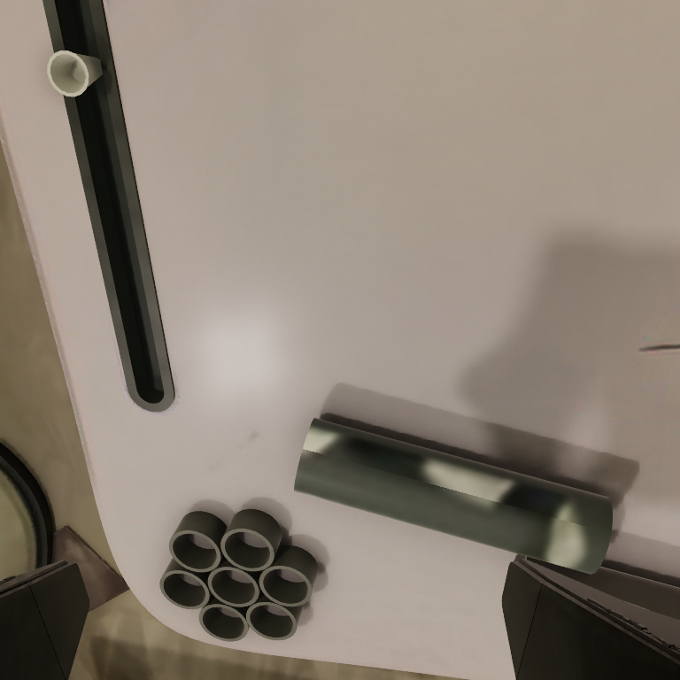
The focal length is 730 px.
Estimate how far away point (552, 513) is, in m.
0.28
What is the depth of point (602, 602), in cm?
9.0
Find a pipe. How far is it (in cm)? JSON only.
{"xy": [479, 493], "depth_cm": 28.7}
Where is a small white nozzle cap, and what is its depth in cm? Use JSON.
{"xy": [74, 76], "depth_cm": 26.8}
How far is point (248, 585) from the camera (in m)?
0.37
